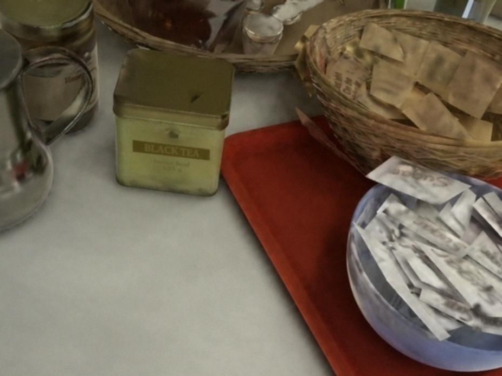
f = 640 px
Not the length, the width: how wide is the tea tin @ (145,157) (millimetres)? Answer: 82 mm.
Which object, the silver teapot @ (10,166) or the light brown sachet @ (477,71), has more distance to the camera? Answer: The light brown sachet.
